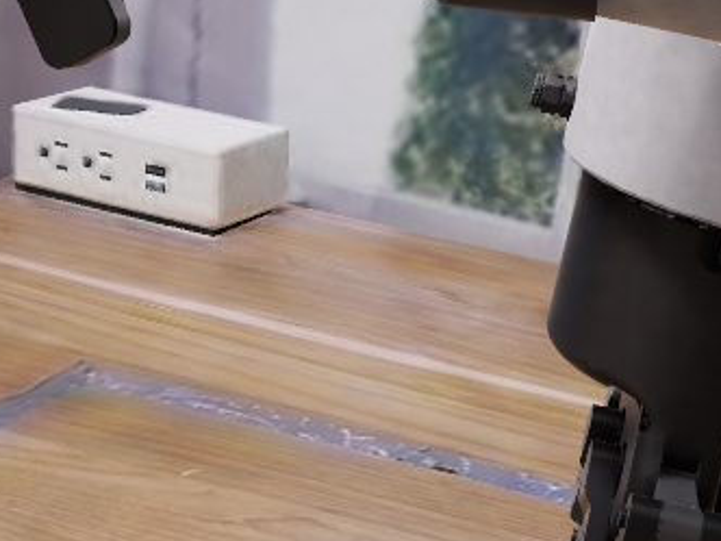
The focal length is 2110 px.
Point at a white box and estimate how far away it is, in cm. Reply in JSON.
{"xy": [163, 181], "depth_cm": 113.4}
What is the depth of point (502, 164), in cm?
115.4
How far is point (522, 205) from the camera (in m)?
1.154
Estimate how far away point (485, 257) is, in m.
1.137
